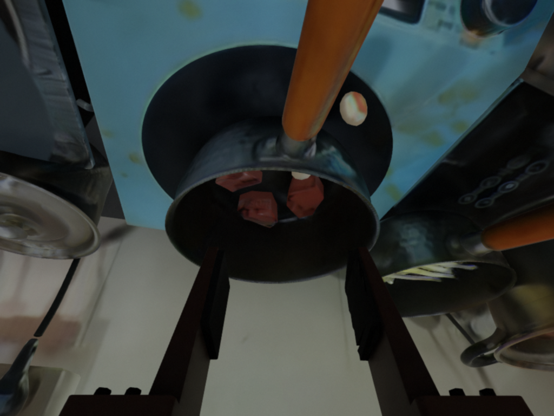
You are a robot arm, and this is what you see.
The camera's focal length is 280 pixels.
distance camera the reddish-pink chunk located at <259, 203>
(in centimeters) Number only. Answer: 30.6
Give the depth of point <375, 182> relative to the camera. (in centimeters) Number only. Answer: 30.8
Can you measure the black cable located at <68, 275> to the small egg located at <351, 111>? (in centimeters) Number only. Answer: 41.3
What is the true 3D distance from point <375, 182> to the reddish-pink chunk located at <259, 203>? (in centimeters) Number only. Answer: 13.0
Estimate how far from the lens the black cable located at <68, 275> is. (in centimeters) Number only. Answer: 38.0
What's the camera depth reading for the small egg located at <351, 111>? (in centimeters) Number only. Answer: 22.1
